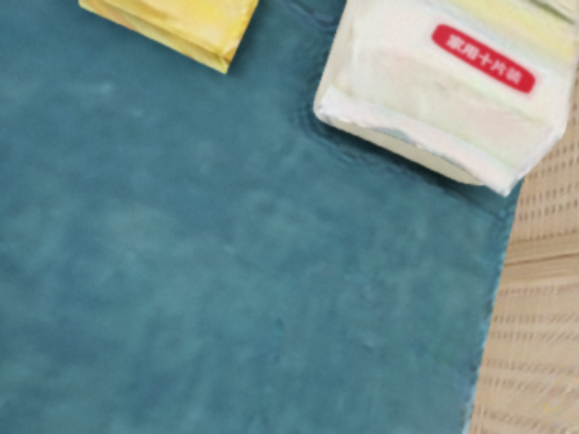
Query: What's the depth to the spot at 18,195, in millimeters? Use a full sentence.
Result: The range from the camera to the spot at 18,195 is 183 millimetres.
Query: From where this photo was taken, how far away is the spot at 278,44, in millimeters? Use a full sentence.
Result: The spot at 278,44 appears at a camera distance of 236 millimetres.
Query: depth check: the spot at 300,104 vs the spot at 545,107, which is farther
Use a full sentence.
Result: Checking the spot at 300,104 against the spot at 545,107, the farther from the camera turns out to be the spot at 300,104.
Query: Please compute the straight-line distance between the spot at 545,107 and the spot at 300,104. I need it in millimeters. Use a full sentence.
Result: A string stretched from the spot at 545,107 to the spot at 300,104 would measure 114 millimetres.
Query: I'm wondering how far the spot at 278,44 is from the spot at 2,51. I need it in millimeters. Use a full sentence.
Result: The distance separating the spot at 2,51 and the spot at 278,44 is roughly 128 millimetres.
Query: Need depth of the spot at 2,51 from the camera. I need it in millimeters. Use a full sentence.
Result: The estimated depth of the spot at 2,51 from the camera is 192 millimetres.
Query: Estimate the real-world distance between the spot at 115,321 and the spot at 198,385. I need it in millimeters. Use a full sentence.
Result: A string stretched from the spot at 115,321 to the spot at 198,385 would measure 44 millimetres.
